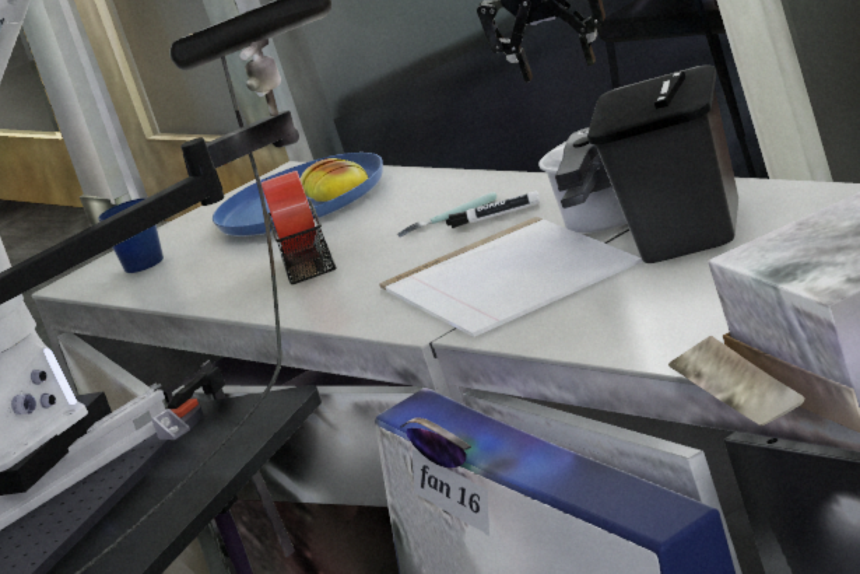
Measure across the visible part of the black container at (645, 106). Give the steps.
Real size ≈ 14.1 cm
Opposite edges: (591, 121), (714, 88)
Size in the image = √((714 − 591)² + (121 − 88)²) = 127 px
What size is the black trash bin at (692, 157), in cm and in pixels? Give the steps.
Real size ≈ 14.8 cm
Opposite edges: (659, 129), (708, 249)
Size in the image = √((708 − 659)² + (249 − 129)²) = 130 px
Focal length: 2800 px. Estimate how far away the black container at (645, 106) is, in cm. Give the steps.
Distance from the camera = focal length × real size ÷ size in the image = 2800 × 14.1 ÷ 127 = 310.9 cm
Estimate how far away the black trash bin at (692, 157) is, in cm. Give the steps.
Distance from the camera = focal length × real size ÷ size in the image = 2800 × 14.8 ÷ 130 = 318.8 cm
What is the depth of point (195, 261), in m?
3.750
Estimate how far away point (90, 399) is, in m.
3.228
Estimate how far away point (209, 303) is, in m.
3.539
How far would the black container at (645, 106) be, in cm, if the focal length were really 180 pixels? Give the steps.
Distance from the camera = focal length × real size ÷ size in the image = 180 × 14.1 ÷ 127 = 20.0 cm
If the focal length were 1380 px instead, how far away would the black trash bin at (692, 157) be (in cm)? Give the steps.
Distance from the camera = focal length × real size ÷ size in the image = 1380 × 14.8 ÷ 130 = 157.1 cm
